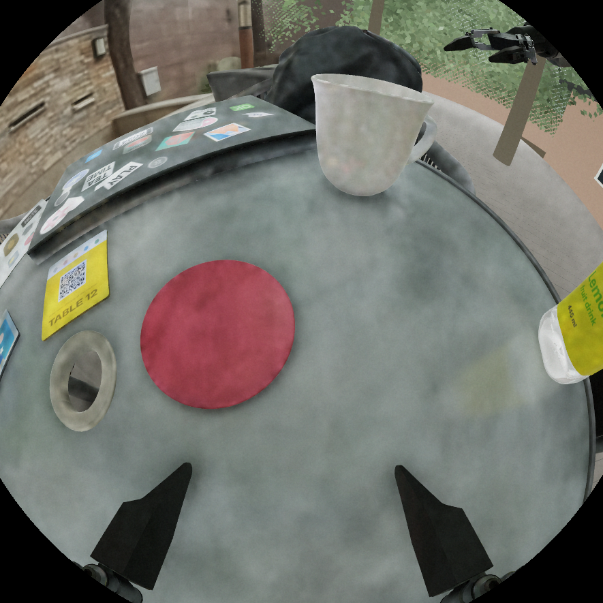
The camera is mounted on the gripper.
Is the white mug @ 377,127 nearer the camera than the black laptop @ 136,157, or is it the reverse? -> The white mug.
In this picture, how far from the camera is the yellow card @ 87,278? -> Approx. 0.142 metres.
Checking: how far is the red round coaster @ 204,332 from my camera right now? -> Approx. 0.124 metres.
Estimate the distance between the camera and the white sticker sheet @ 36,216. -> Approx. 0.205 metres.
